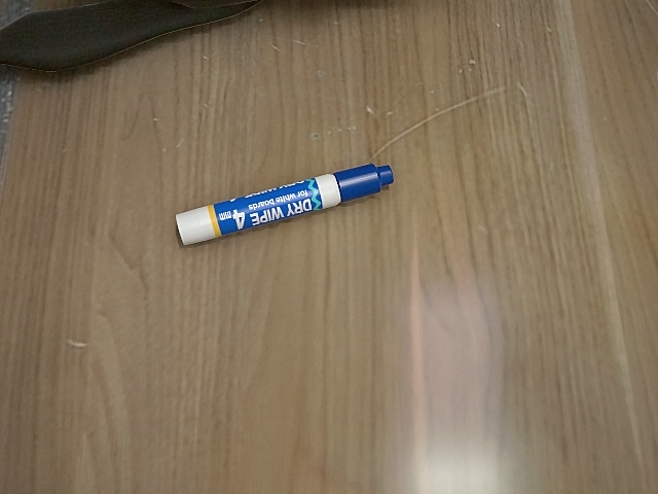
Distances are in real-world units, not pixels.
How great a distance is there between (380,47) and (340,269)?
5.99 inches

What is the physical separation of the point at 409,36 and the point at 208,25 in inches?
5.07

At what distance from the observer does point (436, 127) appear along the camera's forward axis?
457 mm

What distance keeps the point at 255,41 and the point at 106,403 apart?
239 millimetres

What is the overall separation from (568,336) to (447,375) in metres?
0.068

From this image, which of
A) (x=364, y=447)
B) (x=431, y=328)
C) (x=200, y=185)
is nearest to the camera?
(x=364, y=447)

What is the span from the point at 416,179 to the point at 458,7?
130 mm

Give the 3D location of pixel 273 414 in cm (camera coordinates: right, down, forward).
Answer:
(-2.8, 8.5, 38.9)

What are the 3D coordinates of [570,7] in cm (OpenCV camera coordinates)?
(15.6, -15.4, 49.2)

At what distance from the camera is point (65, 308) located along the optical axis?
0.412 m

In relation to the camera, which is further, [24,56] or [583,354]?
[24,56]

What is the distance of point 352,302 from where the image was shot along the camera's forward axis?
0.413 metres

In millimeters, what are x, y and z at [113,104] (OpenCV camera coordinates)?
(-131, -87, 464)

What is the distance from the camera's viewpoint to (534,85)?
468 millimetres

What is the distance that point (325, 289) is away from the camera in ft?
1.364

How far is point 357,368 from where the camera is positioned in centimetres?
39.8

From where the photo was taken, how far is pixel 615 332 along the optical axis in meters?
0.405

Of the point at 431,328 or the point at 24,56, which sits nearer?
the point at 431,328

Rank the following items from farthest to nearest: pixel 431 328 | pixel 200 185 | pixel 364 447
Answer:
1. pixel 200 185
2. pixel 431 328
3. pixel 364 447

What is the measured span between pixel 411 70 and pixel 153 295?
20.8 cm

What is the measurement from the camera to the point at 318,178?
42.4 cm

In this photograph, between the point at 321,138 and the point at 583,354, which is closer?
the point at 583,354

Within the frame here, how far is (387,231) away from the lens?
429 millimetres
